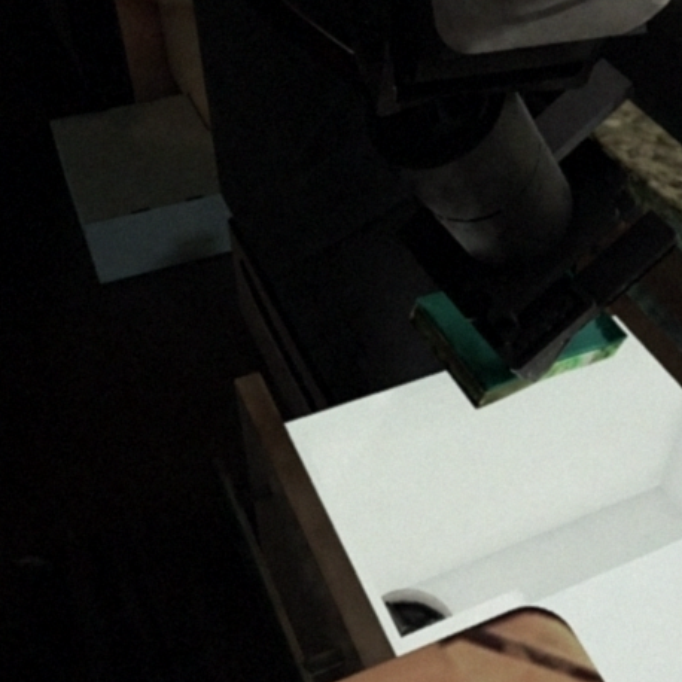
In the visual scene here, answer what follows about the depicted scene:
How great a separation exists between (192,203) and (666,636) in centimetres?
129.4

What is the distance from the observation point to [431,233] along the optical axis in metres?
0.453

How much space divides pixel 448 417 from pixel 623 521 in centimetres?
28.4

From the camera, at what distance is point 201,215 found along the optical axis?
69.72 inches

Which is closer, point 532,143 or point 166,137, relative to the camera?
point 532,143

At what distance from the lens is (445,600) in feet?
2.653

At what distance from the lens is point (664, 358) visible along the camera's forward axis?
0.613m

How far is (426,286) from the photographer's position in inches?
28.48

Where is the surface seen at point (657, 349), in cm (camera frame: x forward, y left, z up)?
(61.8, -21.6, -0.6)

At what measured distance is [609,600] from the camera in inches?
22.41

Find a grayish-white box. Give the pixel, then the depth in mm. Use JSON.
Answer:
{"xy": [140, 167], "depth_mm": 1820}

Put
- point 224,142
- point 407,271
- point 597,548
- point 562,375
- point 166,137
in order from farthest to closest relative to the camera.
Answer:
point 166,137 → point 224,142 → point 597,548 → point 407,271 → point 562,375

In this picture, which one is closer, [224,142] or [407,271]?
[407,271]

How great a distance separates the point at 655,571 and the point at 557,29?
1.372 ft

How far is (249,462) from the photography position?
678 mm

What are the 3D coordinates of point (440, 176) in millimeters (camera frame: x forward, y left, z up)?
(343, -37, 62)

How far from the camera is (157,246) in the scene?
70.10 inches

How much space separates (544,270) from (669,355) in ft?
0.761
